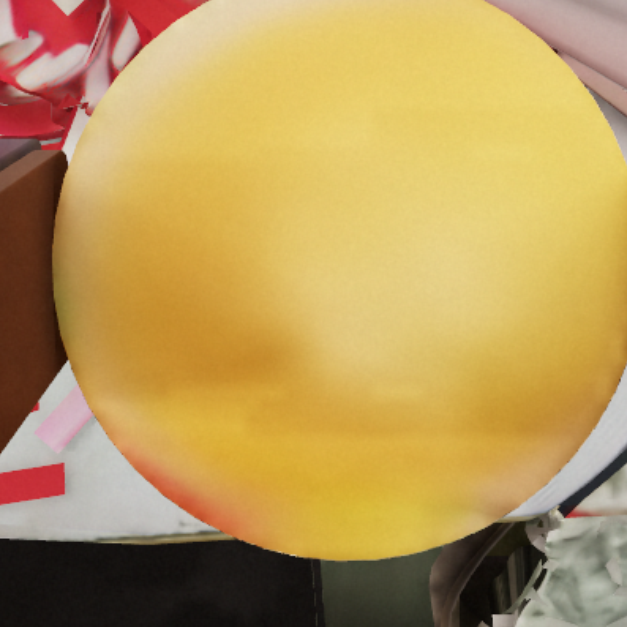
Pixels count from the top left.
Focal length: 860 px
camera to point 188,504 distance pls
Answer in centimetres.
Looks like 8.7 cm.
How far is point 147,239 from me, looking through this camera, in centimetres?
Looks like 8.7 cm.
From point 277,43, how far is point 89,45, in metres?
They're about 0.369 m apart.
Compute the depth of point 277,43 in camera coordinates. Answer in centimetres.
That's 8.6 cm.
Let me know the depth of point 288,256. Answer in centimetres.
Somewhere near 8.6 cm.
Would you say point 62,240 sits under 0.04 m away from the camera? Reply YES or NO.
NO
